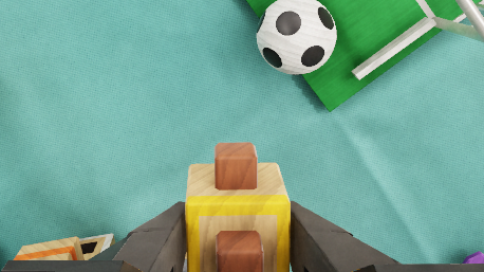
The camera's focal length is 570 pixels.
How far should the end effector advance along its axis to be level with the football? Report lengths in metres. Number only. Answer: 0.116
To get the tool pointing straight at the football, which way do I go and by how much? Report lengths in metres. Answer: right by 0.043, up by 0.042
